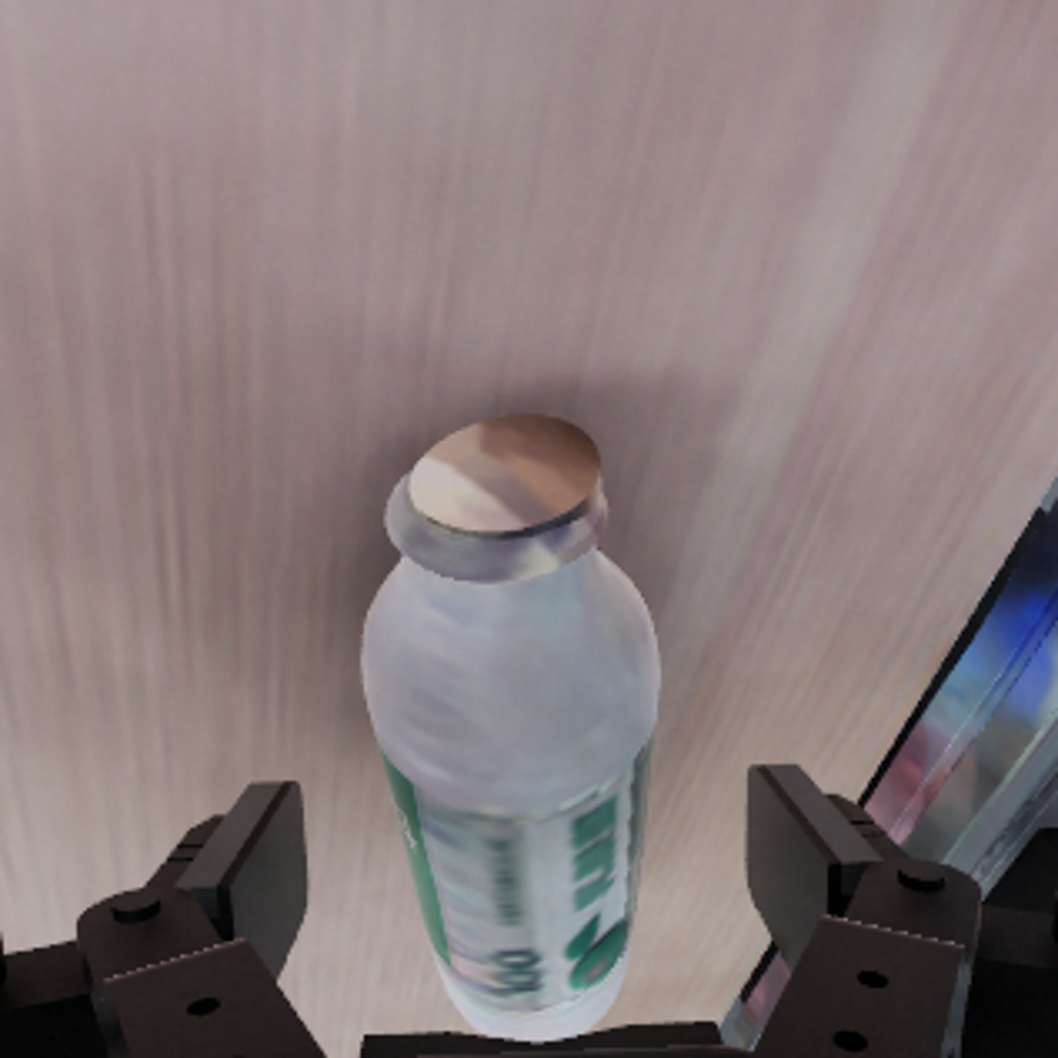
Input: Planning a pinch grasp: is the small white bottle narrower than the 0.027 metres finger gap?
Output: no
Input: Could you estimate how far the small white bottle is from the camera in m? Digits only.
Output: 0.125
